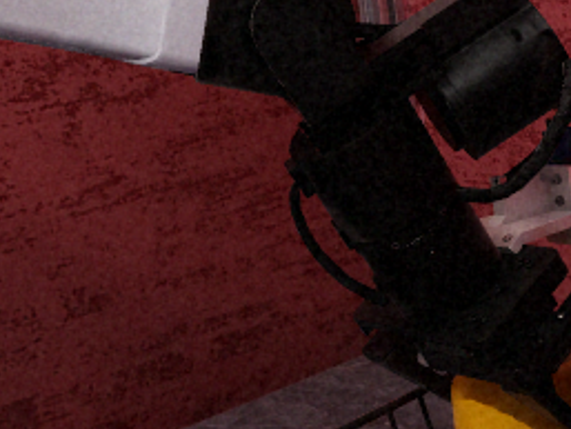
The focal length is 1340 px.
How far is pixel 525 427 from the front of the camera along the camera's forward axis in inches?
25.97

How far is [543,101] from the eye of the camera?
608mm

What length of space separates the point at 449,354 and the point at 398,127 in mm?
116

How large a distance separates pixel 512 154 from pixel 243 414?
1.083 ft

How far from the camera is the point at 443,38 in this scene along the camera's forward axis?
60.3 cm

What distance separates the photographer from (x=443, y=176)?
620mm

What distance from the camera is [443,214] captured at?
2.023ft

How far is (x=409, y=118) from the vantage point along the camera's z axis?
0.606m

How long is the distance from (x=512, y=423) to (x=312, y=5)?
0.235 metres

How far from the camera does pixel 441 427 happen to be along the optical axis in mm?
1016

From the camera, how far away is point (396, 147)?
59.9 centimetres

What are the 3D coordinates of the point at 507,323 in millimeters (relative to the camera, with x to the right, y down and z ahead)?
(103, 50, 615)

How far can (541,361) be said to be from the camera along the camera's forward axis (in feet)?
2.011

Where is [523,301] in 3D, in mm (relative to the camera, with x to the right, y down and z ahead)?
(111, 40, 620)

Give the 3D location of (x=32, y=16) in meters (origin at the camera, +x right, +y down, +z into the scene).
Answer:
(-0.103, -0.081, 0.575)
